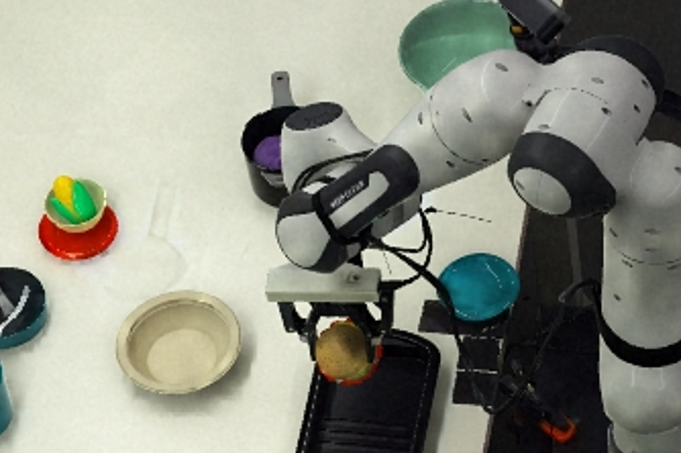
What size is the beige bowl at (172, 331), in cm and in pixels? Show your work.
Physical size ≈ 15.7 cm
Edge pixels: (116, 341), (240, 341)
Apparent size = 240 - 116 = 124 px
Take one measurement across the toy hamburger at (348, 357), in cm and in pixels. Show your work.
Physical size ≈ 8.2 cm
Edge pixels: (320, 334), (370, 375)
Apparent size = √((370 - 320)² + (375 - 334)²) = 65 px
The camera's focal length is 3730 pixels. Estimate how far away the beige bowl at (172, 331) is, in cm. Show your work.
Distance = focal length × physical size / apparent size = 3730 × 15.7 / 124 = 472.3 cm
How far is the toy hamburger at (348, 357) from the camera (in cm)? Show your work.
Distance = focal length × physical size / apparent size = 3730 × 8.2 / 65 = 470.6 cm
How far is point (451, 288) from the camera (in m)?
4.67
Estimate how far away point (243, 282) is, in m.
4.73
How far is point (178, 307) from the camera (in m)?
4.69
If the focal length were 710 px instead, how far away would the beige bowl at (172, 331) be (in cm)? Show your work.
Distance = focal length × physical size / apparent size = 710 × 15.7 / 124 = 89.9 cm
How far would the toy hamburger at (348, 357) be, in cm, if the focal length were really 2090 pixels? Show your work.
Distance = focal length × physical size / apparent size = 2090 × 8.2 / 65 = 263.7 cm
